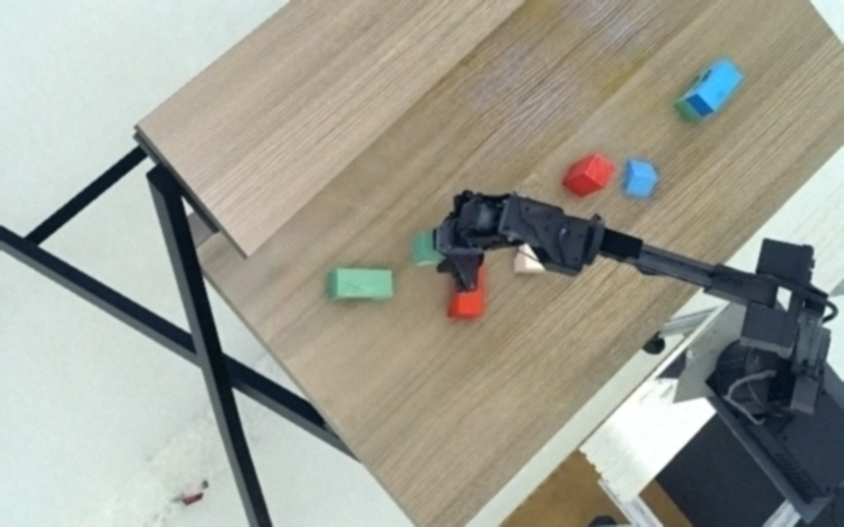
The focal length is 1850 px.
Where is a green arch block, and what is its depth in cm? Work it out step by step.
Location: (376, 287)
Endpoints: (328, 284), (391, 284)
Apparent size = 391 - 328 = 63 px
Actual size ~ 6.6 cm
Distance from the camera = focal length * actual size / apparent size = 1850 * 6.6 / 63 = 193.8 cm
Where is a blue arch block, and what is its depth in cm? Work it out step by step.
Location: (722, 86)
Endpoints: (695, 110), (732, 66)
Apparent size = sqrt((732 - 695)**2 + (110 - 66)**2) = 57 px
Actual size ~ 6.6 cm
Distance from the camera = focal length * actual size / apparent size = 1850 * 6.6 / 57 = 214.2 cm
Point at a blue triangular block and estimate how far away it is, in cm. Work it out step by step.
Location: (645, 173)
Endpoints: (636, 196), (643, 162)
Apparent size = sqrt((643 - 636)**2 + (196 - 162)**2) = 35 px
Actual size ~ 4.0 cm
Distance from the camera = focal length * actual size / apparent size = 1850 * 4.0 / 35 = 211.4 cm
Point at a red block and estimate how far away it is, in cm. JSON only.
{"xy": [583, 170], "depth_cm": 201.7}
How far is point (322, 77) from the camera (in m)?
1.83
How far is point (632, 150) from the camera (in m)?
2.10
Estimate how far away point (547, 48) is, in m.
2.08
